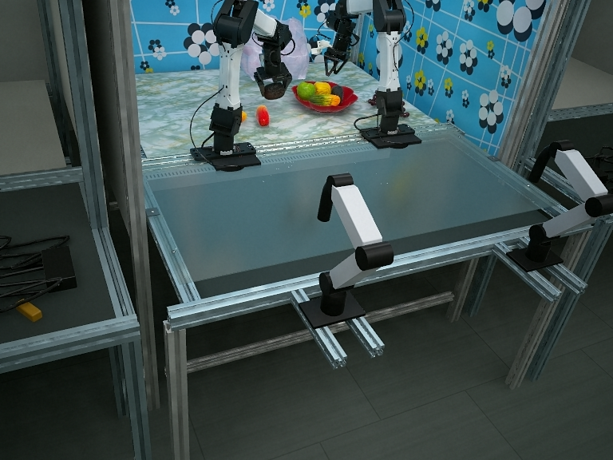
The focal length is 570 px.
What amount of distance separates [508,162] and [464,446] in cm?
97.6

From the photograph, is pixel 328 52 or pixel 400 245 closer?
pixel 400 245

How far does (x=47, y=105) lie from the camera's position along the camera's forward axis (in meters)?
1.99

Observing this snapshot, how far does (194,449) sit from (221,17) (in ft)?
4.29

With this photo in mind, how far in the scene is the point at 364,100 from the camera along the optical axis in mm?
2312

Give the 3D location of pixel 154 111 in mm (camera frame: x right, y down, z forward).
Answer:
(-540, -421, 2031)

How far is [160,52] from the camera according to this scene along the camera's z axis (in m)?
2.34

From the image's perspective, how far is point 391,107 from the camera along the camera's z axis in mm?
1982

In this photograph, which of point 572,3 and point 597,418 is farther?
point 597,418

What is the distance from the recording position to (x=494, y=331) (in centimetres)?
238.1

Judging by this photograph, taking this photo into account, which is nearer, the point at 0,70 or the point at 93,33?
the point at 93,33

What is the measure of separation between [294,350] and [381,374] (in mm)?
335

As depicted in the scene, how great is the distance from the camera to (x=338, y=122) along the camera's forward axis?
6.911ft

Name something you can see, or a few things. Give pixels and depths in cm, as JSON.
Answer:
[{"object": "red flower shaped plate", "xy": [346, 101], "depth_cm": 222.7}]

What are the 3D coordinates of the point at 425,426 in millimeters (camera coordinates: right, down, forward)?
(406, 671, 1960)

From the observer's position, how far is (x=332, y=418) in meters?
1.95

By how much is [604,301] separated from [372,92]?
143.3 centimetres

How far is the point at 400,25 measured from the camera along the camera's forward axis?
189.7cm
